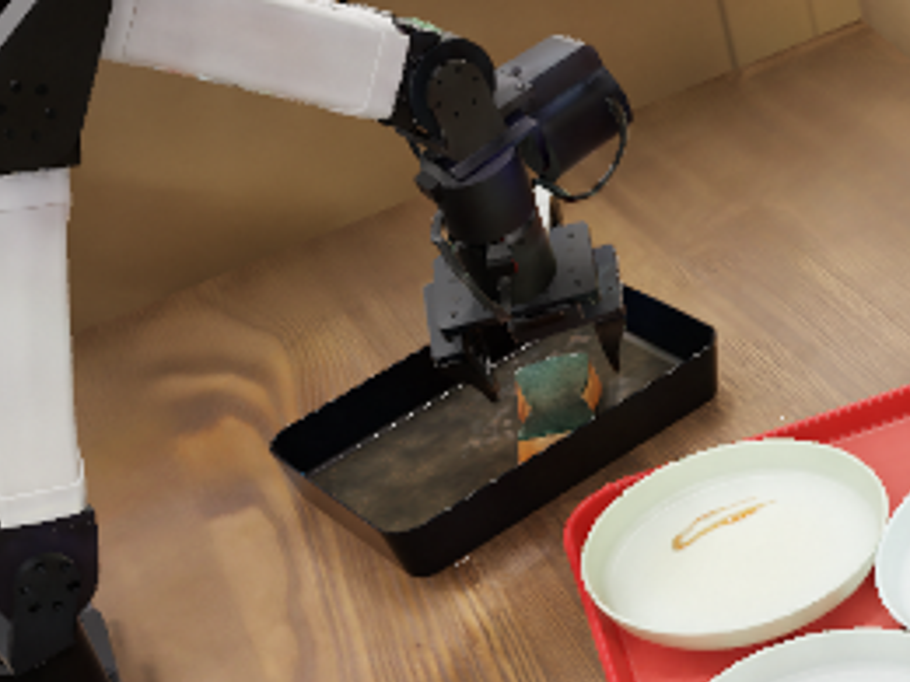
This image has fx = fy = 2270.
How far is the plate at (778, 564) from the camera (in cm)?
134.0
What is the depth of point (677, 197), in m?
1.748
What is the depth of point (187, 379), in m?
1.711
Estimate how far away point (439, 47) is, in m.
1.272
